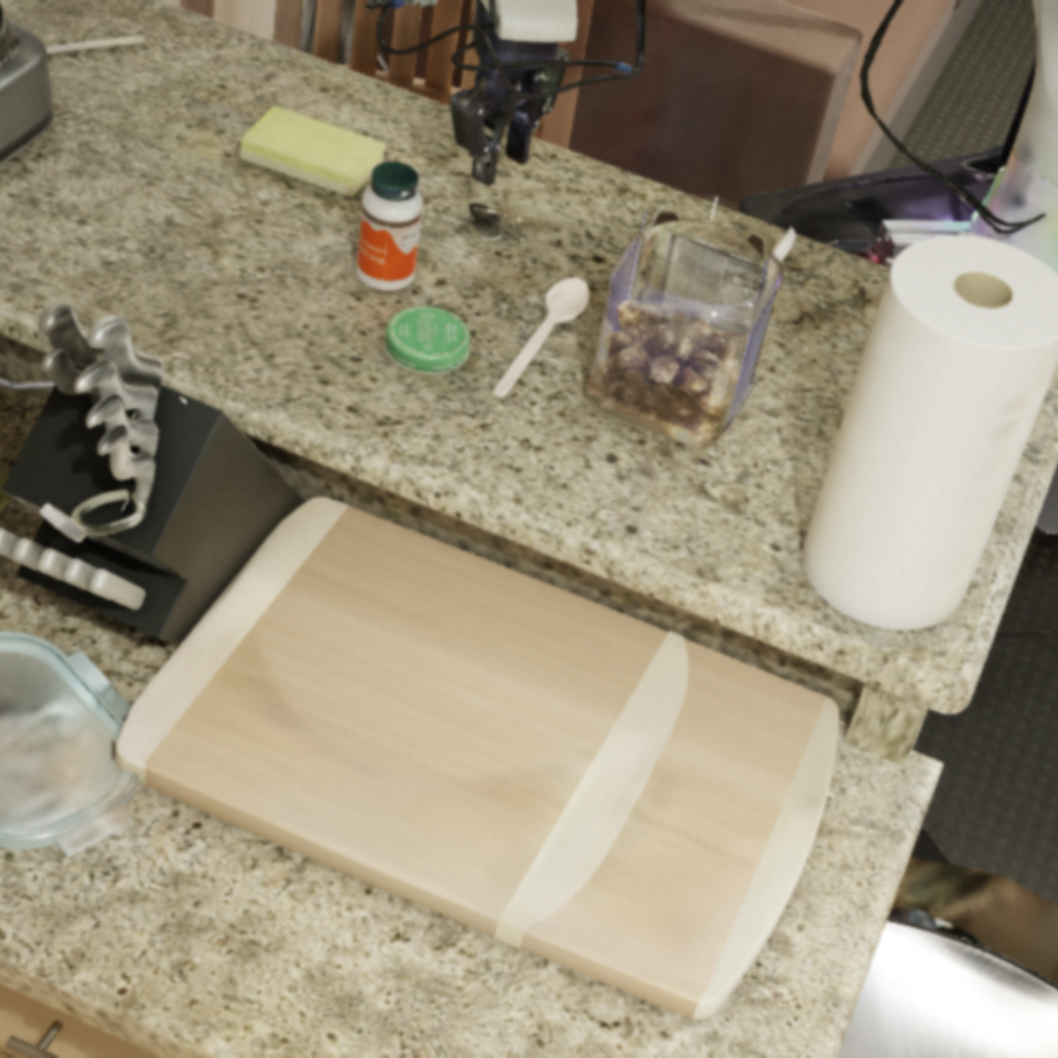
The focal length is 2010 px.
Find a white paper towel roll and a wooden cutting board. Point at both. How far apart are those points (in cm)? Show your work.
White paper towel roll: at (919, 422), depth ~ 141.3 cm
Wooden cutting board: at (513, 690), depth ~ 155.7 cm
Gap across the image ~ 35.5 cm
Depth gap = 155.7 - 141.3 = 14.4 cm
Straight-line distance = sqrt(gap across the image**2 + depth gap**2) = sqrt(35.5**2 + 14.4**2) = 38.3 cm
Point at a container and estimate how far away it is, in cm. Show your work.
Pixel: (685, 369)
Edge pixels: (653, 433), (717, 196)
Size in the image = sqrt((717 - 653)**2 + (433 - 196)**2) = 245 px
Actual size ~ 19.9 cm
Distance from the camera = focal length * actual size / size in the image = 2010 * 19.9 / 245 = 163.3 cm
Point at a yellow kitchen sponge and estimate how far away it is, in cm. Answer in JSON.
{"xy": [303, 138], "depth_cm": 185.3}
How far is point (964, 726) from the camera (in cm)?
283.4
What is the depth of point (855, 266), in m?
1.894
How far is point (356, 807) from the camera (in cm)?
145.1
